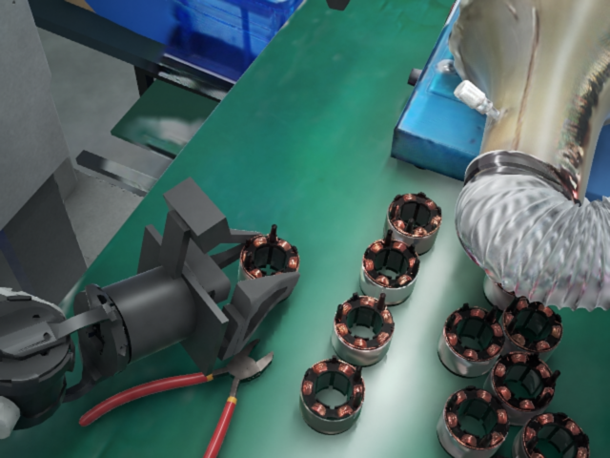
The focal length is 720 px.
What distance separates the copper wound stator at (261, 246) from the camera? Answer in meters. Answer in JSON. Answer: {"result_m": 0.600}
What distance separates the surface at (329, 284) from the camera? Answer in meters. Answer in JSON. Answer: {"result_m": 0.640}
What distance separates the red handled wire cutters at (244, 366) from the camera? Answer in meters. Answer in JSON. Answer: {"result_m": 0.580}
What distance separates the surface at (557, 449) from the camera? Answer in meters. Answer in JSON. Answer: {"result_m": 0.558}
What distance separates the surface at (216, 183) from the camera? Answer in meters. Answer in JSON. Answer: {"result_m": 0.702}
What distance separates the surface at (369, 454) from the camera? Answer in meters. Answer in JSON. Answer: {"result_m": 0.552}
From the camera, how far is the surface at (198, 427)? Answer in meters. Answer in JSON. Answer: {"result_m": 0.559}
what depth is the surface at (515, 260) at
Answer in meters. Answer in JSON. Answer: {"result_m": 0.462}
